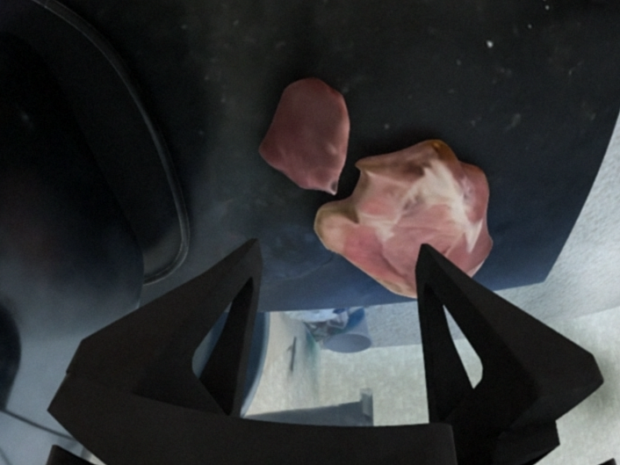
Q: sideways offset the pink pork slab at (386, 242) vs gripper
Tell me briefly.
A: My estimate is 2.9 cm to the right.
Q: Would you say the point at (82, 193) is less than 8 cm from the gripper's fingertips? (yes/no)
A: no
Q: Is the point at (375, 188) less than 3 cm away from the gripper tips or not? (yes/no)
A: no
Q: Distance from the jaw tips to the pink pork slab at (386, 242) along the approach axis? Tell me briefly.
A: 6.4 cm forward.
